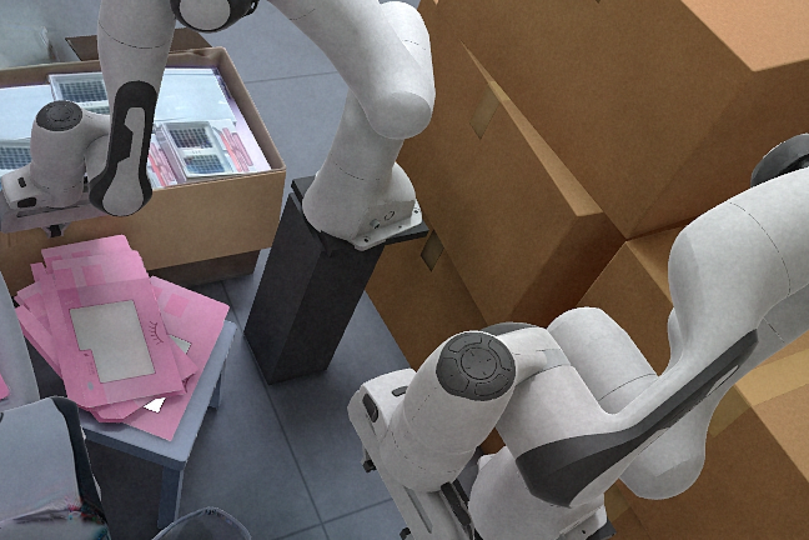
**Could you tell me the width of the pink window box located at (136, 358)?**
0.19 m

